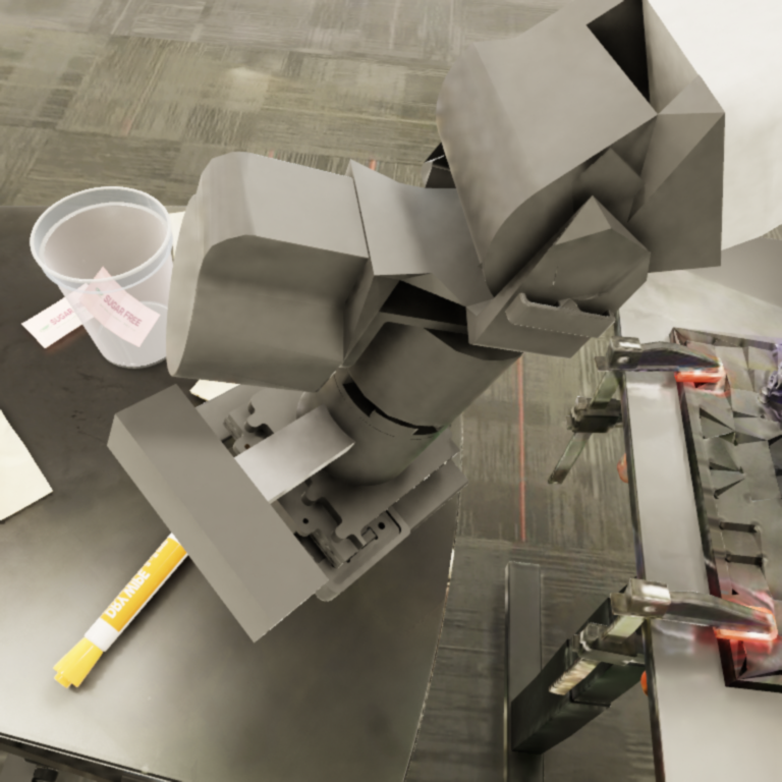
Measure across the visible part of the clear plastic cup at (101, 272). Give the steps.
Actual size ≈ 12.3 cm
Endpoints: (101, 187), (101, 354)
Apparent size = 354 - 187 = 167 px
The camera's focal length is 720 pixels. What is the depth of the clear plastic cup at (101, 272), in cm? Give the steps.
Distance from the camera = focal length * actual size / apparent size = 720 * 12.3 / 167 = 53.0 cm
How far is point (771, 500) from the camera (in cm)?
54.9
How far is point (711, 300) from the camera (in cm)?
67.9
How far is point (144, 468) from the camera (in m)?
0.253
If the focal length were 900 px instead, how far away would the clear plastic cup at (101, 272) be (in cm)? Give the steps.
Distance from the camera = focal length * actual size / apparent size = 900 * 12.3 / 167 = 66.3 cm
